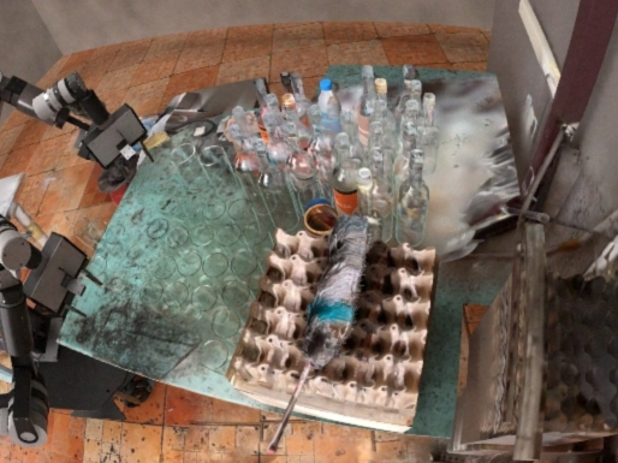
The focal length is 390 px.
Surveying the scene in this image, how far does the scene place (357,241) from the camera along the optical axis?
1.920 feet

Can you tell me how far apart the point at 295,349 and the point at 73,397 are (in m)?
1.01

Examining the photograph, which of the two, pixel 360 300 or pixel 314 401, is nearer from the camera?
pixel 314 401

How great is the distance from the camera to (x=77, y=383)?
110.3 cm

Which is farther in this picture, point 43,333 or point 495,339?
point 43,333

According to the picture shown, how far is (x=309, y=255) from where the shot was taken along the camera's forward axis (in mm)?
681

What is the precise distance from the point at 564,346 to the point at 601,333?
0.06 meters

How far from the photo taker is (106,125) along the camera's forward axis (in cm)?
77.9

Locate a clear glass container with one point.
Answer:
(173,298)

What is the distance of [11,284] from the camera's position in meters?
0.52

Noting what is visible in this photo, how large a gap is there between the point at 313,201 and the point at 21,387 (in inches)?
29.31

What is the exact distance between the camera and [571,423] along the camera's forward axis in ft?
1.36

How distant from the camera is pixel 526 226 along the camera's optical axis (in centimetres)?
54.8

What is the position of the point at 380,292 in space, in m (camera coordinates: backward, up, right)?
(-0.616, -0.099, 0.115)

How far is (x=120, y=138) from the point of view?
824mm

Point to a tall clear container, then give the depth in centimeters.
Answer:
(189, 173), 101.1 centimeters

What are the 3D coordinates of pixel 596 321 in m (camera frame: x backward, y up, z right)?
(-0.484, -0.144, 0.451)

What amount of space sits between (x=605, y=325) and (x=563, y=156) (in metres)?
0.40

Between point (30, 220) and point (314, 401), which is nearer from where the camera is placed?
point (314, 401)
